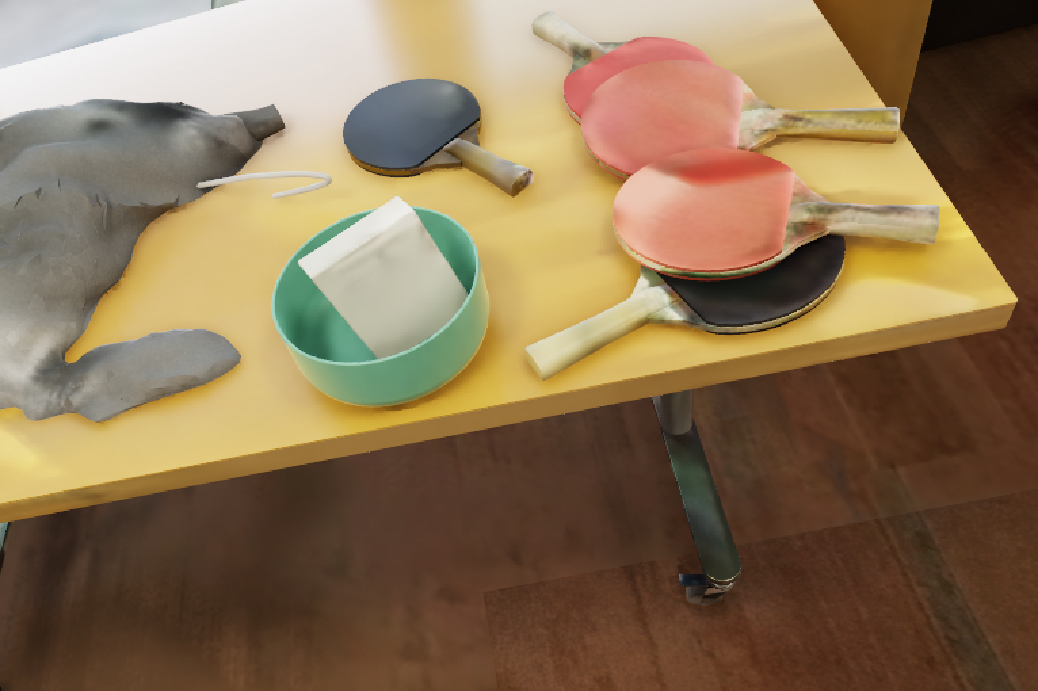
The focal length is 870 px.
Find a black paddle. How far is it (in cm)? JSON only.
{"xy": [773, 297], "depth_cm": 66.9}
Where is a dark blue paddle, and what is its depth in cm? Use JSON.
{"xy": [434, 115], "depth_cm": 91.0}
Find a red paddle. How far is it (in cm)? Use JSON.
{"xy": [736, 222], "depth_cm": 70.3}
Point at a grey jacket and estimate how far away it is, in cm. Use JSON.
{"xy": [57, 182], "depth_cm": 87.2}
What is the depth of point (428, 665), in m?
1.365
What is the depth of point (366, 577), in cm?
148.2
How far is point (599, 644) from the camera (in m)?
1.322
